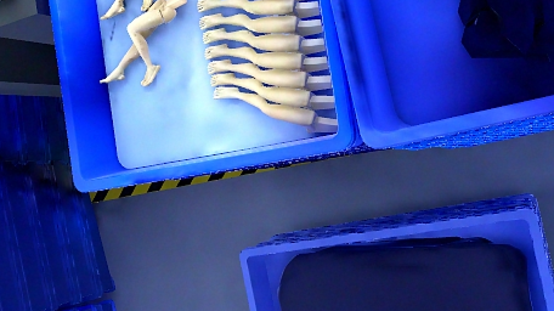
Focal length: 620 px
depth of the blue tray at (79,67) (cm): 100
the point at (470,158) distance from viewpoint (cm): 152
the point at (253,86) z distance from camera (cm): 92
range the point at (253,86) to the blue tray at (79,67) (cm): 30
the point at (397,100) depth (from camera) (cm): 78
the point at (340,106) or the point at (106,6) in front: point at (340,106)
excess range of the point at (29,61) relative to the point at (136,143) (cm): 56
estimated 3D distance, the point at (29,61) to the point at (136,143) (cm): 73
